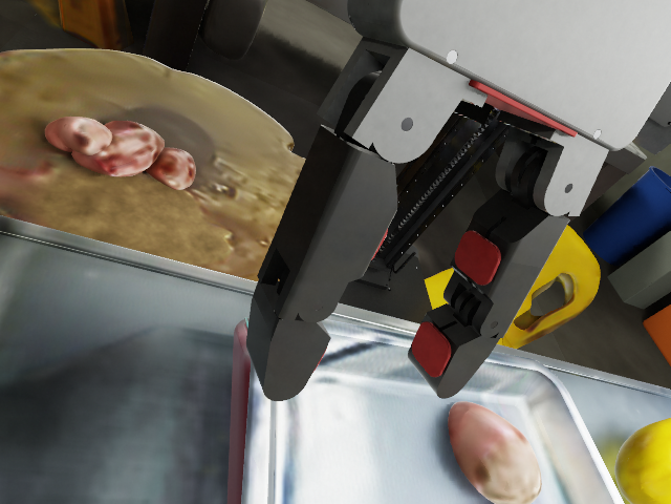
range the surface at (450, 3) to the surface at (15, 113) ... 70.8 cm.
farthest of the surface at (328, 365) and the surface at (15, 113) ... The surface at (15, 113).
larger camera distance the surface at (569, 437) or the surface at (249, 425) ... The surface at (569, 437).
